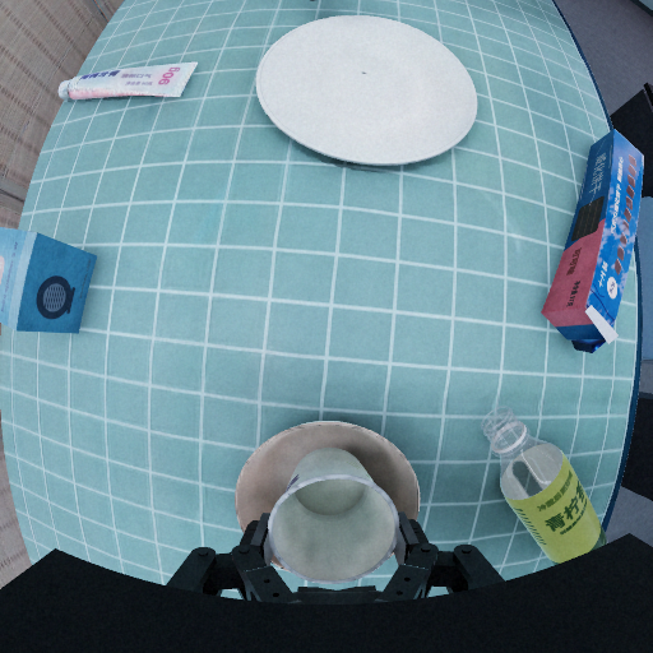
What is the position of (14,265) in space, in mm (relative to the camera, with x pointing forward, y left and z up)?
(167, 229, 45)

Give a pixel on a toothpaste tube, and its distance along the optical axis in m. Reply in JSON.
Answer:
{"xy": [158, 78], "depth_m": 0.248}

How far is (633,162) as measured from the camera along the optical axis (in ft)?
0.669

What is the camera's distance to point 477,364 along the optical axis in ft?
0.805

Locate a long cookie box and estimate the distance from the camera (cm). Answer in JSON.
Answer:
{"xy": [580, 267], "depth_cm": 21.2}

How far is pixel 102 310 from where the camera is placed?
0.246 metres

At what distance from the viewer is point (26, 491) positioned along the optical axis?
235mm

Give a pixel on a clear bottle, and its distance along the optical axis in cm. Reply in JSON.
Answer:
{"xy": [556, 509], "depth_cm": 18.2}

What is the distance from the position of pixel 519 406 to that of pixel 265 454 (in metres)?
0.206

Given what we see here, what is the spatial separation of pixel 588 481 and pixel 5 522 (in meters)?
0.957

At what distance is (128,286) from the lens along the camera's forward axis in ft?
0.810

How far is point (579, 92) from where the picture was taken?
0.257 metres

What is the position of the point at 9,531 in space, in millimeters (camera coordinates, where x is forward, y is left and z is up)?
(365, 648, -419)

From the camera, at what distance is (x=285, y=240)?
248 millimetres

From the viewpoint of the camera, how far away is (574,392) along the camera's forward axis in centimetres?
24.2

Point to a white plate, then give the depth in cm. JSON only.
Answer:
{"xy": [342, 73], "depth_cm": 25.5}

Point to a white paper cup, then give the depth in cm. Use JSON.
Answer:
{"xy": [323, 505], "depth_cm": 22.5}

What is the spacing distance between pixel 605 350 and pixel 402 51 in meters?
0.358

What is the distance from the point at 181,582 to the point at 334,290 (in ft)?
0.683
